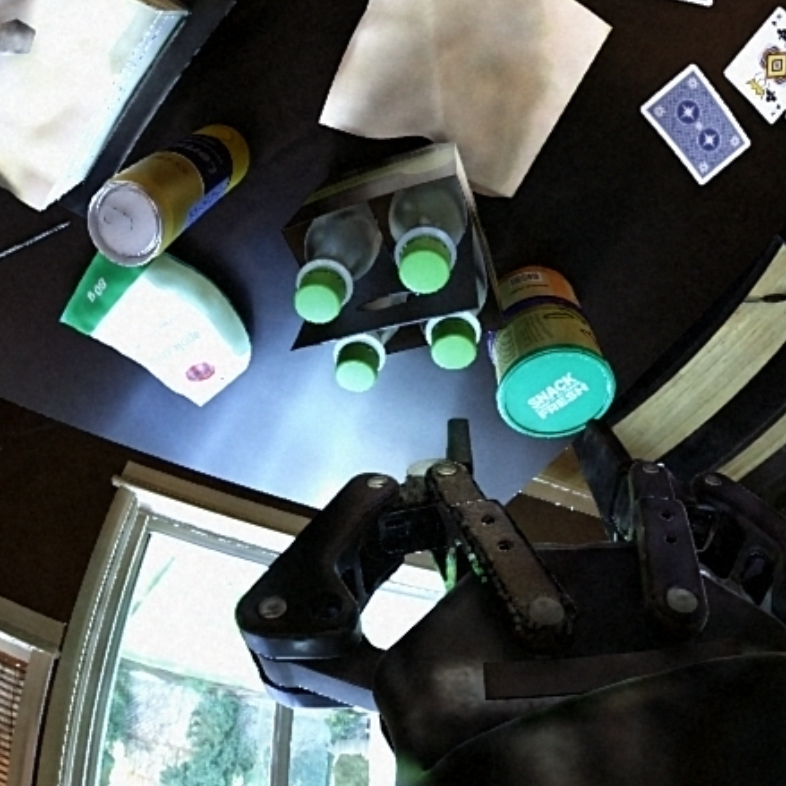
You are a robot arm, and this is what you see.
TCP to the beige paper napkin seen at <437, 2> along tool axis ... 15.7 cm.
hand-cam up/down offset from the tool axis to the beige paper napkin seen at <437, 2> ... Up by 24.1 cm.
gripper tip distance to the snack bag seen at <167, 303> ... 36.8 cm.
claw alignment to the surface at <165, 326> ... Left by 30.0 cm, then up by 1.0 cm.
required lateral move for the beige paper napkin seen at <437, 2> ... Left.
the surface at <430, 362> vs the surface at <512, 314> gripper proximity ... The surface at <512, 314>.
